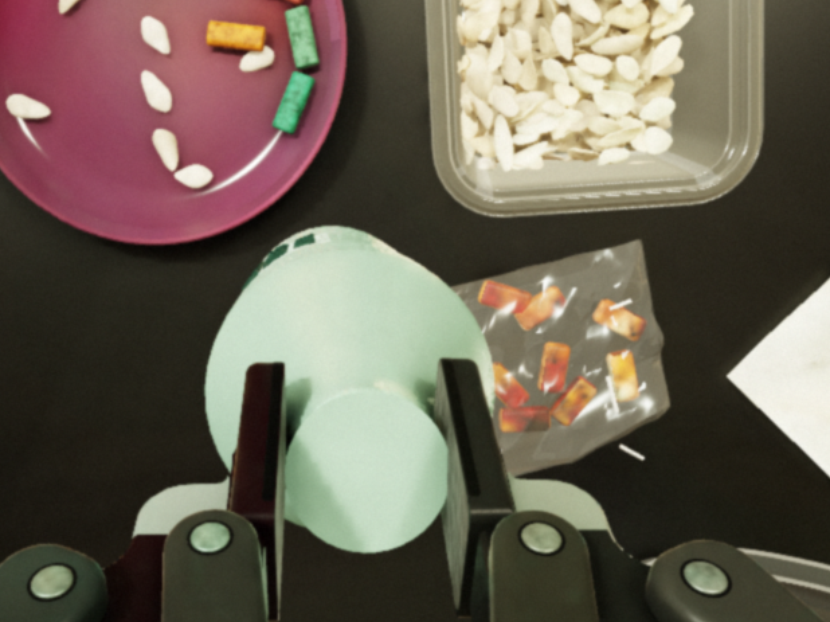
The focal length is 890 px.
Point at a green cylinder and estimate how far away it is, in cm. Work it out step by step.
Position in the image: (302, 85)
Opposite edges: (282, 131), (304, 74)
Span in the image = sqrt((304 - 282)**2 + (131 - 74)**2) = 61 px
True span ~ 2.9 cm
Depth = focal length * true span / span in the image = 890 * 2.9 / 61 = 42.3 cm
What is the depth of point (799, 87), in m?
0.44
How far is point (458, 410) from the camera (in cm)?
13.5
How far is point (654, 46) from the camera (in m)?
0.42
